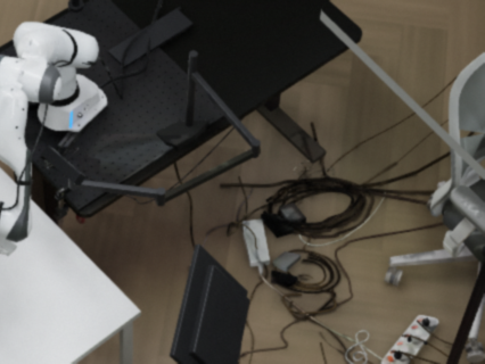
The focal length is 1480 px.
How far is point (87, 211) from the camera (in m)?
4.516
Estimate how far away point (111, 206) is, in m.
5.438
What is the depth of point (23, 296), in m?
4.380
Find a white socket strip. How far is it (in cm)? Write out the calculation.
Pixel: (255, 257)
Endpoints: (246, 249), (267, 245)
Size in pixels = √((267 − 246)² + (249 − 245)²) = 21 px
True size ≈ 8.0 cm
Distance from the camera = focal length × true size / size in pixels = 1480 × 8.0 / 21 = 563.8 cm
